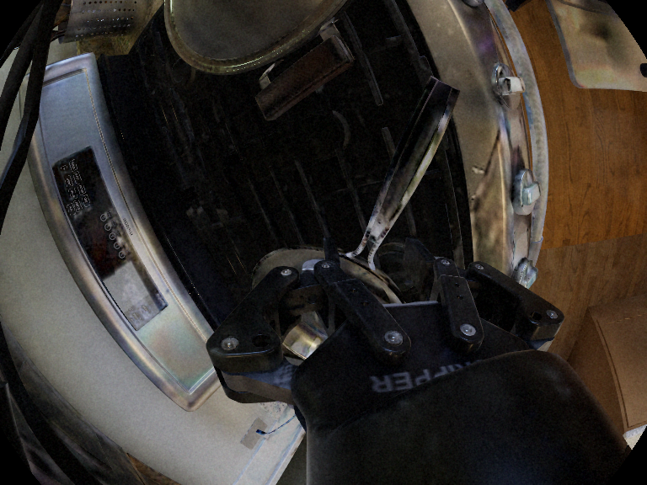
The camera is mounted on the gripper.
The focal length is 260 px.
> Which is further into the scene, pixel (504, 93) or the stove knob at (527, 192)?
stove knob at (527, 192)
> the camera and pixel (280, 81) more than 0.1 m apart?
yes
